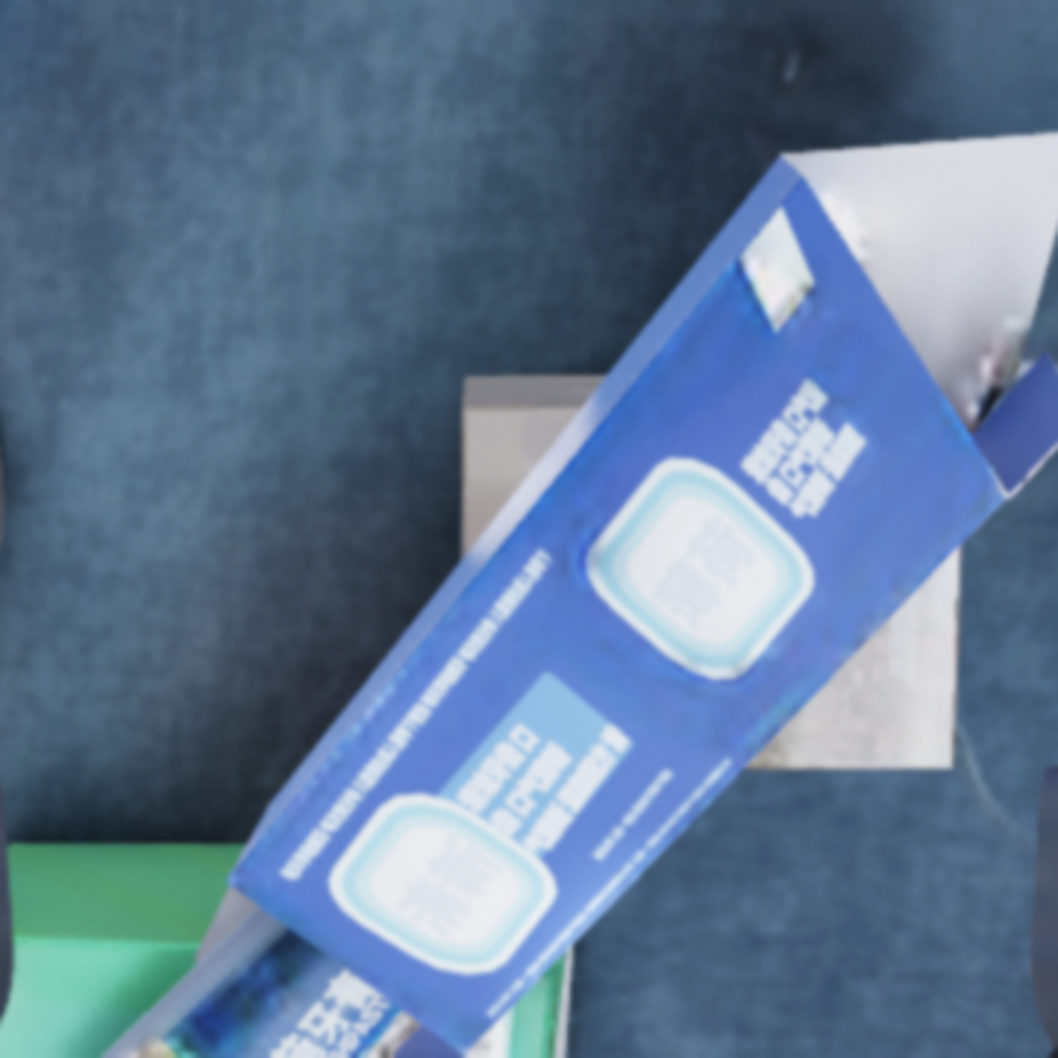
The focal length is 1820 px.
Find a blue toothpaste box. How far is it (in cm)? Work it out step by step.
Position in the image: (601, 724)
Opposite edges: (376, 990), (1054, 132)
Size in the image = sqrt((1054 - 376)^2 + (990 - 132)^2) = 1094 px
Actual size: about 21.8 cm
Distance = focal length * actual size / size in the image = 1820 * 21.8 / 1094 = 36.3 cm
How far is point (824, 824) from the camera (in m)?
0.470
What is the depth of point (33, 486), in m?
0.442
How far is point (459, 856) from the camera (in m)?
0.358
